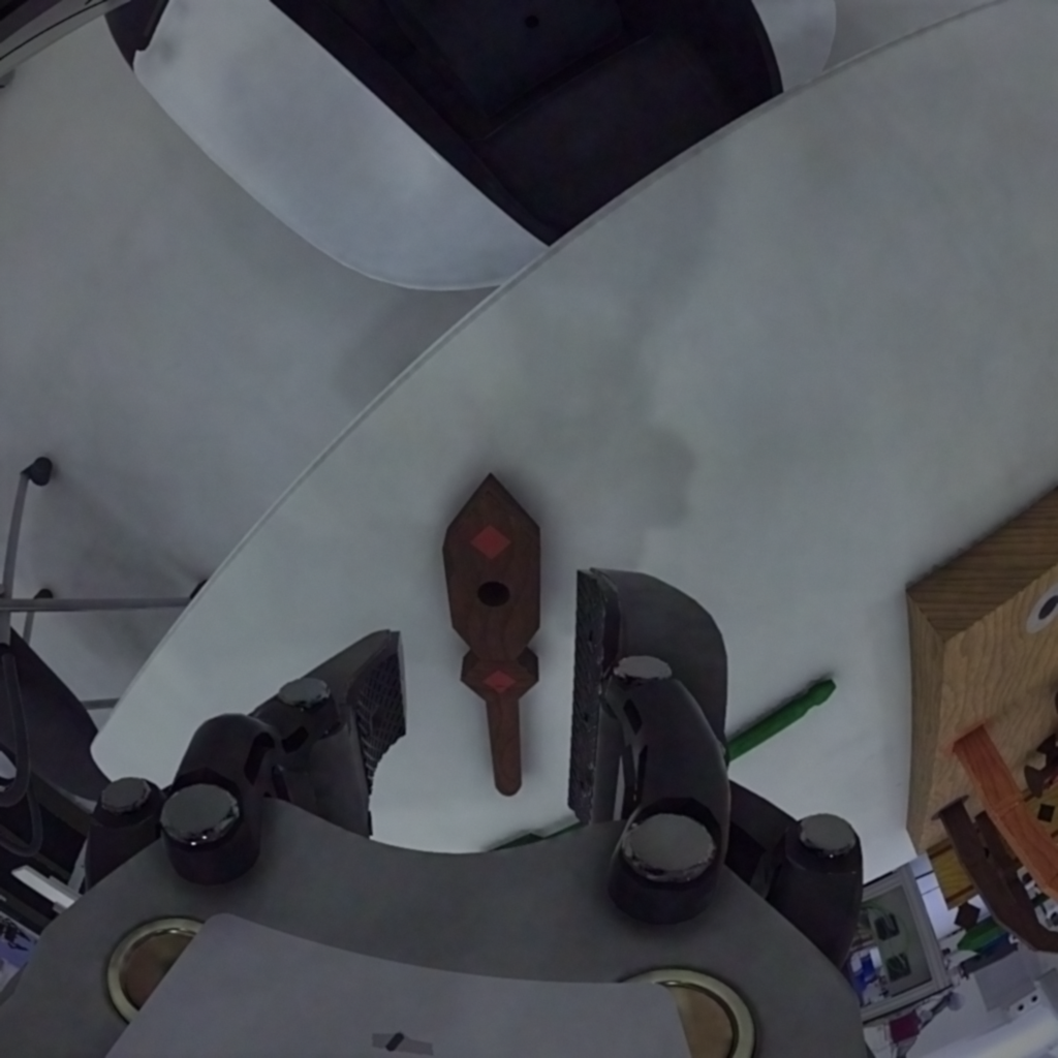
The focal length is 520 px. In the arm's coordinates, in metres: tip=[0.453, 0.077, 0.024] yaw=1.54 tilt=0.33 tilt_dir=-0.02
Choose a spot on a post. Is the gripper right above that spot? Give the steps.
Post: at (505, 526)
Going straight down, the gripper lands at: (495, 614)
Error right in the picture: about 0.003 m
Error up in the picture: about 0.027 m
Picture right, in the arm's axes = (cos(yaw), sin(yaw)) = (cos(1.54), sin(1.54)) = (0.031, 1.000)
Picture up, in the arm's axes = (-sin(yaw), cos(yaw)) = (-1.000, 0.031)
Move = error right * picture right + error up * picture up = 0.003 * (0.031, 1.000) + 0.027 * (-1.000, 0.031) = (-0.027, 0.004) m
Target = tip + move = (0.453, 0.077) + (-0.027, 0.004) = (0.426, 0.081) m
Length of the move = sqrt((-0.027)^2 + 0.004^2) = 0.027 m
Lined up (within 0.02 m)? 0.027 >= 0.02, so no
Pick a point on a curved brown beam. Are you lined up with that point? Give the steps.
Curved brown beam: at (963, 827)
Going straight down, the gripper lands at: (495, 614)
Error right in the picture: about 0.259 m
Error up in the picture: about -0.153 m
Picture right, in the arm's axes = (cos(yaw), sin(yaw)) = (cos(1.54), sin(1.54)) = (0.031, 1.000)
Picture up, in the arm's axes = (-sin(yaw), cos(yaw)) = (-1.000, 0.031)
Move = error right * picture right + error up * picture up = 0.259 * (0.031, 1.000) + (-0.153) * (-1.000, 0.031) = (0.161, 0.254) m
Target = tip + move = (0.453, 0.077) + (0.161, 0.254) = (0.614, 0.331) m
Length of the move = sqrt(0.161^2 + 0.254^2) = 0.301 m
Lined up (within 0.02 m)? 0.301 >= 0.02, so no
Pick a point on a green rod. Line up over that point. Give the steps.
Green rod: at (810, 699)
Going straight down, the gripper lands at: (495, 614)
Error right in the picture: about 0.115 m
Error up in the picture: about -0.051 m
Picture right, in the arm's axes = (cos(yaw), sin(yaw)) = (cos(1.54), sin(1.54)) = (0.031, 1.000)
Picture up, in the arm's axes = (-sin(yaw), cos(yaw)) = (-1.000, 0.031)
Move = error right * picture right + error up * picture up = 0.115 * (0.031, 1.000) + (-0.051) * (-1.000, 0.031) = (0.055, 0.113) m
Target = tip + move = (0.453, 0.077) + (0.055, 0.113) = (0.508, 0.190) m
Length of the move = sqrt(0.055^2 + 0.113^2) = 0.126 m
Lined up before moving (within 0.02 m)? 0.126 >= 0.02, so no
